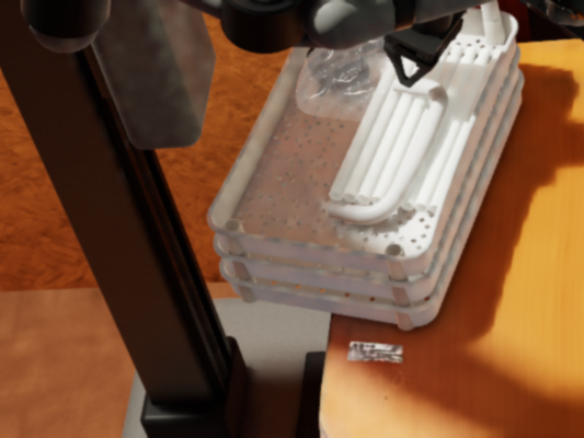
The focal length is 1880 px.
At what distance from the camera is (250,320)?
297.6cm

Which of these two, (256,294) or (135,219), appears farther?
(135,219)

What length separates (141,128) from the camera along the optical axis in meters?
2.283

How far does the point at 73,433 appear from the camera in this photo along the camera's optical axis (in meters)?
3.163

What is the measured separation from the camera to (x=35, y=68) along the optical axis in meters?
2.273

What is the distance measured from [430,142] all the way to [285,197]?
0.188 m

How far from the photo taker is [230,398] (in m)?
2.804

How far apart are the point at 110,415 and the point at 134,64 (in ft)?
3.627

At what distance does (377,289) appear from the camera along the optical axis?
218.9 cm

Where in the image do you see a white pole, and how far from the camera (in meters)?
(433, 185), 2.224 meters

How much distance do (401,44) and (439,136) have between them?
0.141 metres

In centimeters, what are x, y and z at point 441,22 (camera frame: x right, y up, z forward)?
(17.3, 22.9, 218.8)

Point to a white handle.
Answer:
(353, 215)

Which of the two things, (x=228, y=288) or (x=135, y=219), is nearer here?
(x=135, y=219)

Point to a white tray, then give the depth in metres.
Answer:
(399,257), 2.128 metres

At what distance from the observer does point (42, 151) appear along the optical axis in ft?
7.835

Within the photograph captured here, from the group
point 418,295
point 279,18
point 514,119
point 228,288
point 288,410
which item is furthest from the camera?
point 228,288

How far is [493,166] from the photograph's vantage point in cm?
234.2

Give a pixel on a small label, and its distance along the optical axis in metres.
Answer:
(363,354), 2.205 metres

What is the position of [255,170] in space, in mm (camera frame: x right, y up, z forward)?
(-45, 60, 2322)

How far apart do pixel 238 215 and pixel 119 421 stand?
944 millimetres
